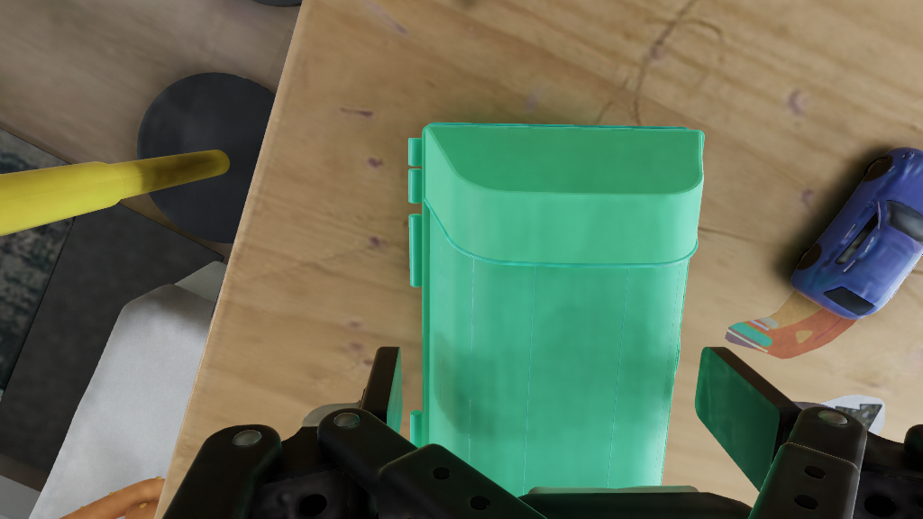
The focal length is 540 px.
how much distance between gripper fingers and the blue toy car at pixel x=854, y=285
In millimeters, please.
132
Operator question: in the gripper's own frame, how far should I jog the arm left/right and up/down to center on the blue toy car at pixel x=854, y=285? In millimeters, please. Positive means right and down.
[125, -10]
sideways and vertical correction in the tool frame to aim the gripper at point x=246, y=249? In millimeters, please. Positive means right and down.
[-113, -20]
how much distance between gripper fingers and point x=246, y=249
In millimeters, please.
132
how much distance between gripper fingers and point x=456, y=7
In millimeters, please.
132
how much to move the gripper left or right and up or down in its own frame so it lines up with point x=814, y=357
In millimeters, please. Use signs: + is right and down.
[131, 30]
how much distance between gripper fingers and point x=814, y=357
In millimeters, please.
148
